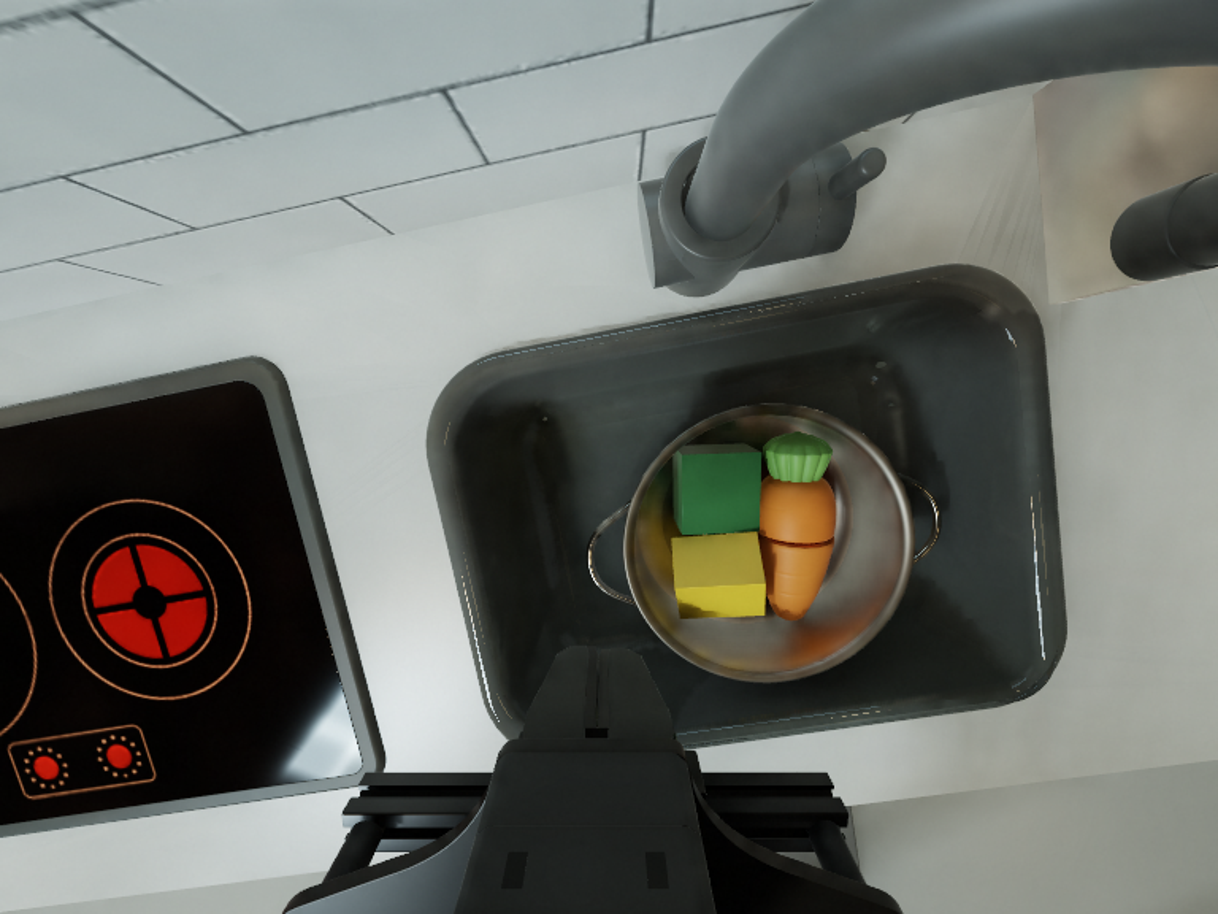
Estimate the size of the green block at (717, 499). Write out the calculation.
True span ≈ 4.2 cm
Edge pixels: (716, 444), (719, 532)
Span in pixels = √((719 − 716)² + (532 − 444)²) = 88 px
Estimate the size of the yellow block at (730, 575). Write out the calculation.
True span ≈ 4.0 cm
Edge pixels: (674, 579), (764, 573)
Span in pixels = √((764 − 674)² + (579 − 573)²) = 90 px
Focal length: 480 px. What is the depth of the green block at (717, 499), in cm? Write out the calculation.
Depth = focal length × true span ÷ span in pixels = 480 × 4.2 ÷ 88 = 22.9 cm
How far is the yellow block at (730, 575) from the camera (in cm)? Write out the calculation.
Depth = focal length × true span ÷ span in pixels = 480 × 4.0 ÷ 90 = 21.3 cm
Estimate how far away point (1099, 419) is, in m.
0.186
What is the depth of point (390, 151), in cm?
13.4
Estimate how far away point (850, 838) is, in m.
0.340
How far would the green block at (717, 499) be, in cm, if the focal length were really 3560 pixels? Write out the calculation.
Depth = focal length × true span ÷ span in pixels = 3560 × 4.2 ÷ 88 = 169.9 cm
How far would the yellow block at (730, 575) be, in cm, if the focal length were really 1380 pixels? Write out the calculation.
Depth = focal length × true span ÷ span in pixels = 1380 × 4.0 ÷ 90 = 61.3 cm
